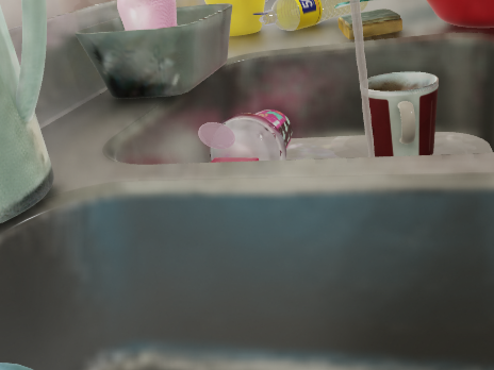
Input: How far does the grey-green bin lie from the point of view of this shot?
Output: 0.565 metres
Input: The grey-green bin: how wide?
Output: 0.073 metres
